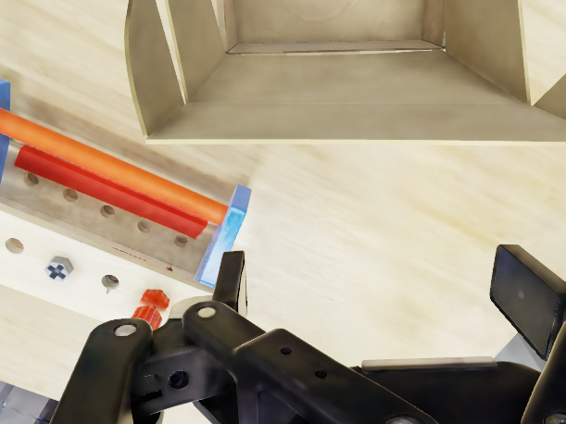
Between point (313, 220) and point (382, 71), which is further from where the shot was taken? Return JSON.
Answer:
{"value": "point (313, 220)"}
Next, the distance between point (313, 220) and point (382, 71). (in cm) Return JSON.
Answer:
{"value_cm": 22}
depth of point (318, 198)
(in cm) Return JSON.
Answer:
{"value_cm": 48}
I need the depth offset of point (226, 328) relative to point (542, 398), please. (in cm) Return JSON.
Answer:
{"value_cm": 3}
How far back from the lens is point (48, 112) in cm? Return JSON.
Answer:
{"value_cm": 45}
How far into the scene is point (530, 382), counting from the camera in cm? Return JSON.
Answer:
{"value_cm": 9}
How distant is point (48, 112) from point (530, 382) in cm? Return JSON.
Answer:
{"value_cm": 47}
